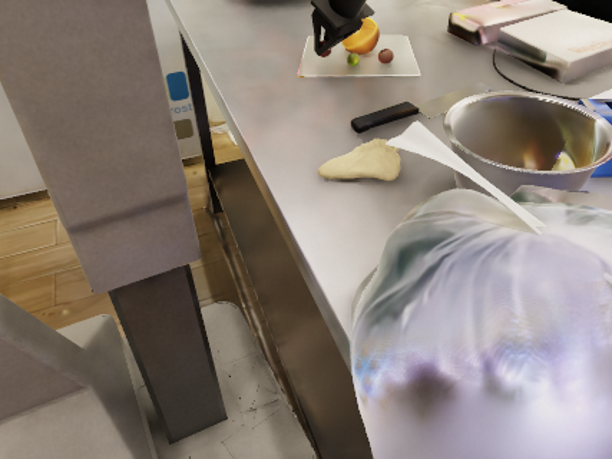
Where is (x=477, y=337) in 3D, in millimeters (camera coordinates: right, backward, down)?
(109, -332, 68)

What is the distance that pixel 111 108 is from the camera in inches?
21.97

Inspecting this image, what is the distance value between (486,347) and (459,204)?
0.401 feet

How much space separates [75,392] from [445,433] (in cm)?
69.4

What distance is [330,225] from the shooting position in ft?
2.053

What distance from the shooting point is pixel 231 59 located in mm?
1026

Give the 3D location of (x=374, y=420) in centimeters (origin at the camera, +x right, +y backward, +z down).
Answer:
(5.0, -38.0, 13.9)

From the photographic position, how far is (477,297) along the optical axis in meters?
0.339

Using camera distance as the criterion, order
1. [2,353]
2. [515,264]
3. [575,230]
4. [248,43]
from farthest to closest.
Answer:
[248,43] > [2,353] > [575,230] > [515,264]

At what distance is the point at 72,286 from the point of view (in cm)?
169.1

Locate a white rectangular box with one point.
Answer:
(596,43)

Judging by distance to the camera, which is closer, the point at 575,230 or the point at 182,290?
the point at 575,230

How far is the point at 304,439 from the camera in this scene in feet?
3.321

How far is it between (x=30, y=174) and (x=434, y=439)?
6.644 feet

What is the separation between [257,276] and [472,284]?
1101 mm

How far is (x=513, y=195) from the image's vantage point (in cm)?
50.1

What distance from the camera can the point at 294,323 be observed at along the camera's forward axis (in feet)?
4.217

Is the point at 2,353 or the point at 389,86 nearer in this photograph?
the point at 2,353

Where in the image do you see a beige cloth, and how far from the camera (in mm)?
(389,164), 698 mm

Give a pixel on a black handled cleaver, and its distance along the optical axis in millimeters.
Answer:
[447, 101], 853 millimeters
